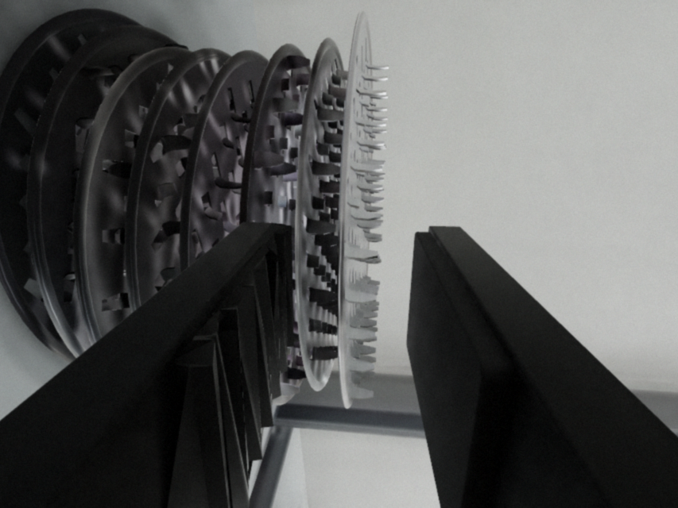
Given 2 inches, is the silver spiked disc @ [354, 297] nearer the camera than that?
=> No
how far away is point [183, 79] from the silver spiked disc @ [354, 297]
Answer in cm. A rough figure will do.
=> 7 centimeters
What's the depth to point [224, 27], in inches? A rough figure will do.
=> 8 inches
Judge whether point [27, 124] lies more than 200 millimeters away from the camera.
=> No
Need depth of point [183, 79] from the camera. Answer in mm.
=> 97 millimeters
